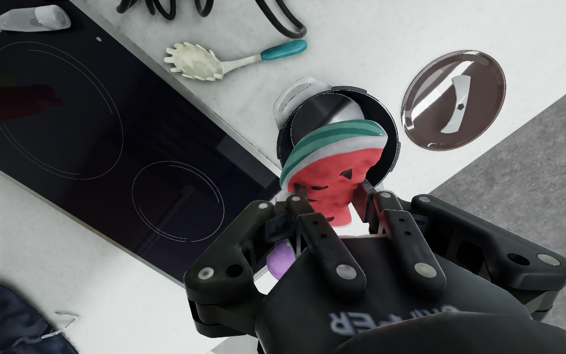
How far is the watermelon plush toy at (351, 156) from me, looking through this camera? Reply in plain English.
11.9 centimeters.
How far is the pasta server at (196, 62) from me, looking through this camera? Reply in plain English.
26.8 centimeters.
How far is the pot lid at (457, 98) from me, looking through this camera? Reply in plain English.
25.1 centimeters.
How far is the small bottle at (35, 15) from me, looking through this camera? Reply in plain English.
24.0 centimeters.
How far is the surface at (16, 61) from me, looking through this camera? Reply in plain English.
27.9 centimeters.
